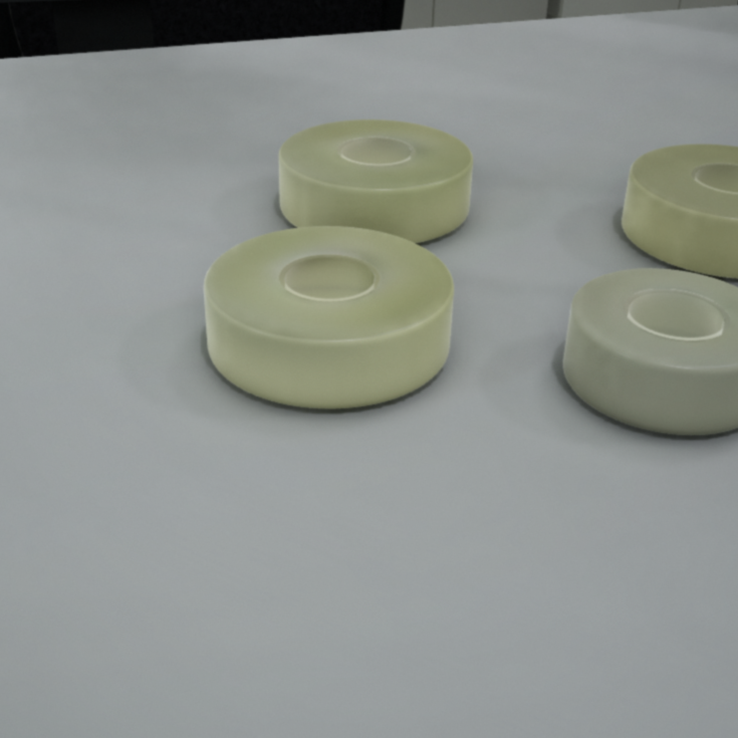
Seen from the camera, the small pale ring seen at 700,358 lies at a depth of 223 mm.
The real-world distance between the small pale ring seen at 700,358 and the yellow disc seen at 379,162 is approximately 143 mm.
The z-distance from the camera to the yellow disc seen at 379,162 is 333 mm.
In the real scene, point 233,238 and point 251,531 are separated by 130 mm, point to point.
